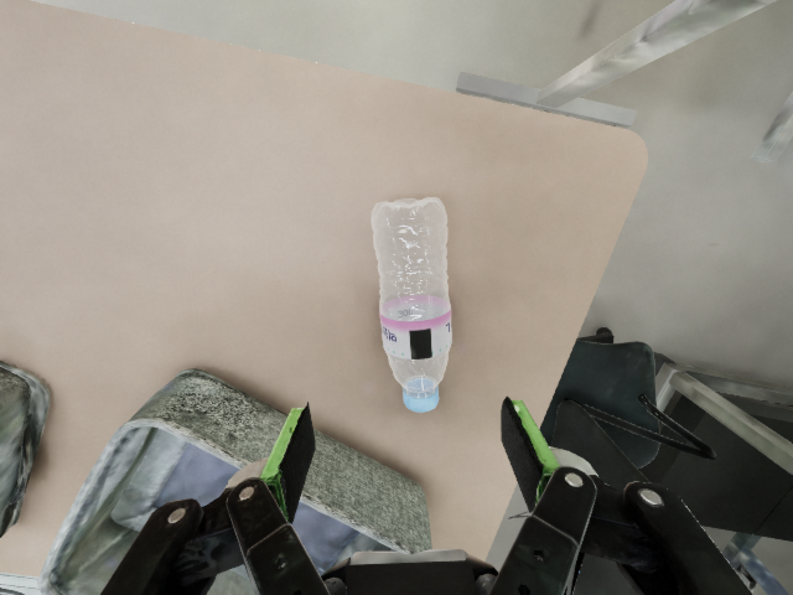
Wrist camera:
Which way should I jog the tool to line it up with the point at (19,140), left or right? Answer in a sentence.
To line up with the point at (19,140), the gripper must shift left.
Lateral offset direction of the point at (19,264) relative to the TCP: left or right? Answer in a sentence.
From the hand's current position, the point at (19,264) is to the left.
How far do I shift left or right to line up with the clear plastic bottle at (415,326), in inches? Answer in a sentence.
The lateral shift required before the jaws line up with the clear plastic bottle at (415,326) is 0.3 inches right.
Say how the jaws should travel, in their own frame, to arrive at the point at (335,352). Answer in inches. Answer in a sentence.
It's 2.4 inches left, 1.7 inches down and 5.1 inches forward in the gripper's frame.
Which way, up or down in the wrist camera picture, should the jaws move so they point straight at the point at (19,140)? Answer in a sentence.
Pointing the TCP at the point at (19,140) means moving it in the image up.
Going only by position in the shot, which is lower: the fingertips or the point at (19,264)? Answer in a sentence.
The fingertips are lower in the shot.
